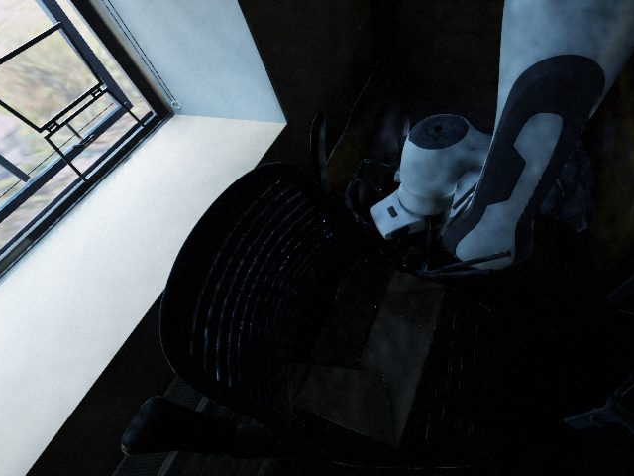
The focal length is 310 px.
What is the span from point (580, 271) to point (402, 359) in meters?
0.527

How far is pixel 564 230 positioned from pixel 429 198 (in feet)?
1.984

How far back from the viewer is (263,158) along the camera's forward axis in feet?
2.610

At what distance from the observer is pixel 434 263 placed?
3.041 feet

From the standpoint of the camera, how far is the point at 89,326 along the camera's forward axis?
0.618 metres

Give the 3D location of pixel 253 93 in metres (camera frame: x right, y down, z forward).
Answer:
(-0.169, -0.383, 0.821)

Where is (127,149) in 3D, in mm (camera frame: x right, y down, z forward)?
(-592, -277, 972)

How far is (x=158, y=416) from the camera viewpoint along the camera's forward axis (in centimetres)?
33.1

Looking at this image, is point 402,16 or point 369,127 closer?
point 369,127

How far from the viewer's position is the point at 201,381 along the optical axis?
43.8 centimetres

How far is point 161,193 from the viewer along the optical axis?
818mm

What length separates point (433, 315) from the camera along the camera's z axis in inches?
24.67

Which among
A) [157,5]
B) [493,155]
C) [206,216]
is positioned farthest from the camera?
[157,5]

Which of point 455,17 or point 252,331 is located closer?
point 252,331

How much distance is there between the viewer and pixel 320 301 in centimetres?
87.6

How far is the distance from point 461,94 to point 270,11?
64.7 cm

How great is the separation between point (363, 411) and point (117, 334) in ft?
1.568

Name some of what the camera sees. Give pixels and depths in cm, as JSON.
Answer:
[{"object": "black office chair", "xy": [298, 319], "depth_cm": 80.1}, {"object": "cardboard box", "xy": [408, 318], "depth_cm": 63.2}]
